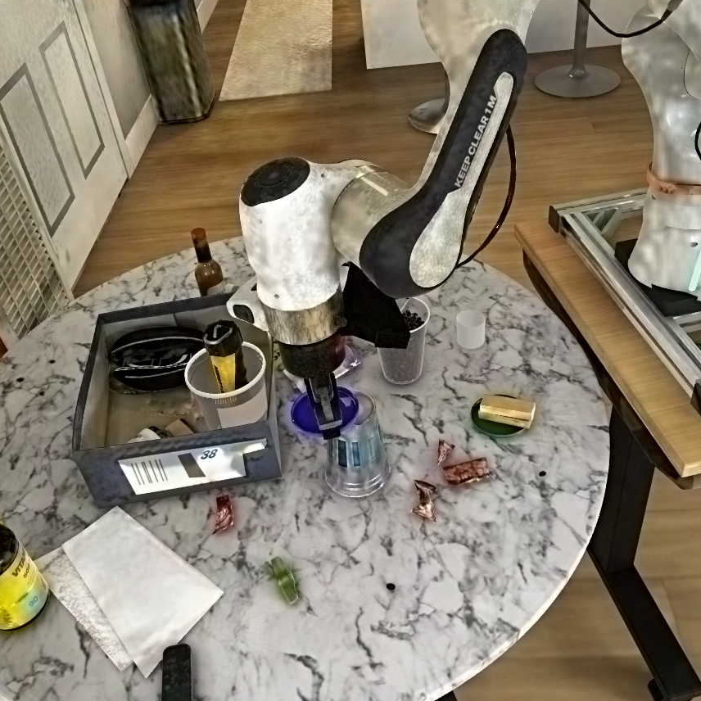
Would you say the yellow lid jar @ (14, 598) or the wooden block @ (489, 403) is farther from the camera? The wooden block, I'd say.
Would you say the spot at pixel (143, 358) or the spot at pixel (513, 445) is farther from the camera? The spot at pixel (143, 358), I'd say.
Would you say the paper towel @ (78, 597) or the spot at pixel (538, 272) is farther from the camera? The spot at pixel (538, 272), I'd say.
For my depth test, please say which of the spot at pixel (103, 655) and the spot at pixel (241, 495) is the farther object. The spot at pixel (241, 495) is deeper.
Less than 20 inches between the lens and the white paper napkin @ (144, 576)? Nope
